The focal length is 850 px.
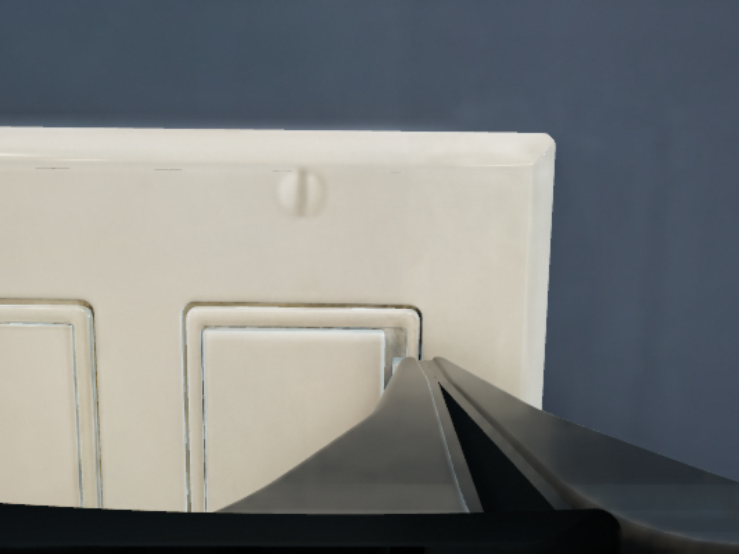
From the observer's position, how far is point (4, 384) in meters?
0.12

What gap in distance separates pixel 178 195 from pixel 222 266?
11 mm

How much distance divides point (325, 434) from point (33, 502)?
0.144 ft

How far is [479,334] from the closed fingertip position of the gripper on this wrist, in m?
0.01

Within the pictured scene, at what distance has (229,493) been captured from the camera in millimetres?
121

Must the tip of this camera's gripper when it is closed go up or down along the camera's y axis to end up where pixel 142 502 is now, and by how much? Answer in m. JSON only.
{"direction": "down", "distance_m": 0.019}

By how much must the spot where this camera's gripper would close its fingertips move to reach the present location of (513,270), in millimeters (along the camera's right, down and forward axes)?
(13, -15, 3)

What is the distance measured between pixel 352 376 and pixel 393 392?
3.6 centimetres

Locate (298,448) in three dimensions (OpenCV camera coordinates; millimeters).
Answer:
(-10, 24, 120)

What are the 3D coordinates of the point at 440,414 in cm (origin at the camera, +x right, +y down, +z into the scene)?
(0.6, 1.2, 7.4)

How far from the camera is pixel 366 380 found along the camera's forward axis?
11.8cm

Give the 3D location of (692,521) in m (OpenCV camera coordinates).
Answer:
(0.015, 0.011, 0.040)

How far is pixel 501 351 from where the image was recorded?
0.12 meters

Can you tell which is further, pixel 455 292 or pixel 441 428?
pixel 455 292

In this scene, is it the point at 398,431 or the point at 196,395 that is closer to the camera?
the point at 398,431

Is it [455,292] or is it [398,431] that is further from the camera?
[455,292]

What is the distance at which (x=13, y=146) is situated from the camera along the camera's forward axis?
115 millimetres

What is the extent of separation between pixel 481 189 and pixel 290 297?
0.03 meters

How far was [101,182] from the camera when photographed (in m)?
0.12

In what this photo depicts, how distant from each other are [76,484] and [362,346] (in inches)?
1.82

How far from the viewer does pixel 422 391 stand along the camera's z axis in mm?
83

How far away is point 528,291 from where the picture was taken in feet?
0.39

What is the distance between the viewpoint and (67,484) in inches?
4.79
